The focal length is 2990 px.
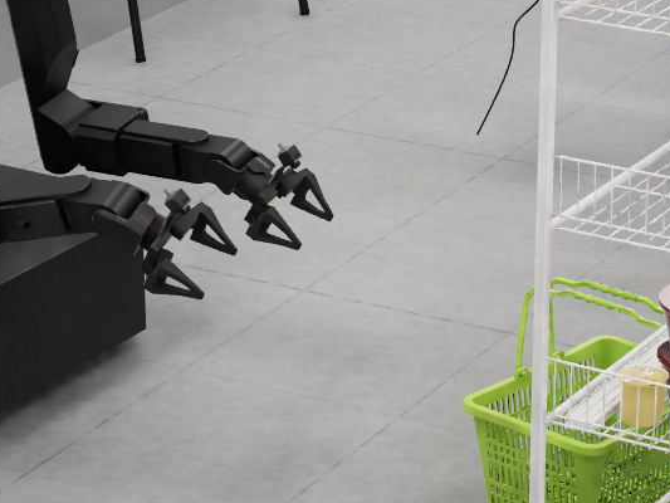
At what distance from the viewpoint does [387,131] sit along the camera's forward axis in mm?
5998

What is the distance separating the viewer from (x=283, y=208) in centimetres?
559.1

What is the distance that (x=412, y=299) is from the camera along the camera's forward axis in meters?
5.164

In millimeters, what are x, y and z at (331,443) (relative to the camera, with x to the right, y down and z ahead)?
(-6, 296, 4621)

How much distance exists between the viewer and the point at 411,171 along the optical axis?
577.4cm

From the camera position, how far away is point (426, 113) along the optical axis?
609.9 centimetres

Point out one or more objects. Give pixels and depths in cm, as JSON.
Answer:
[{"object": "wire rack", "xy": [541, 321], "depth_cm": 371.8}]

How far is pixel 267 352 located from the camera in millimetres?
4953

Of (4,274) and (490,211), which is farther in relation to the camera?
(490,211)

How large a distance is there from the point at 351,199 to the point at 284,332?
655 millimetres

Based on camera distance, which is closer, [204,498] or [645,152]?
[204,498]

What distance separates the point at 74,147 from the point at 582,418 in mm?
1369

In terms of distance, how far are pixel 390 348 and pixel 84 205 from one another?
0.792 meters

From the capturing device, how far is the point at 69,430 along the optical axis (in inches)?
183.86

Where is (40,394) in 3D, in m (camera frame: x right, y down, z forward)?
(-0.472, 0.229, 4.801)

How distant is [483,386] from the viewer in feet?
15.807

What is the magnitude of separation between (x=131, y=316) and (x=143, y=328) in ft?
0.158

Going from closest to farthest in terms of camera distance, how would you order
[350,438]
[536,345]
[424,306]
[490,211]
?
[536,345]
[350,438]
[424,306]
[490,211]
